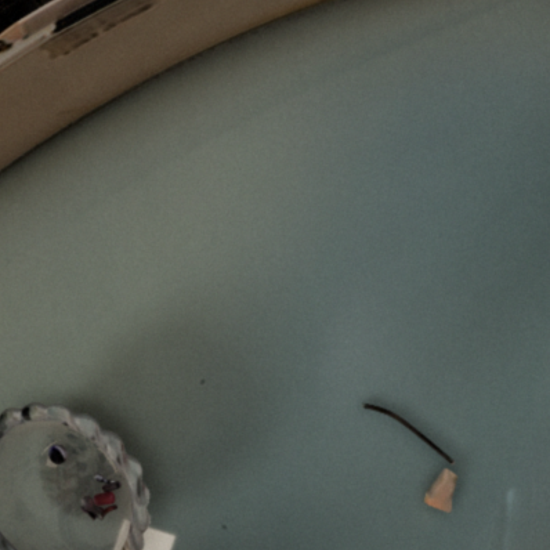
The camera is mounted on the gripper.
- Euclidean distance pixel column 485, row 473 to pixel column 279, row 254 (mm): 173
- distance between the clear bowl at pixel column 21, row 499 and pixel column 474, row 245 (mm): 284
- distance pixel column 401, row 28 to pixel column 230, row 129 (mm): 154
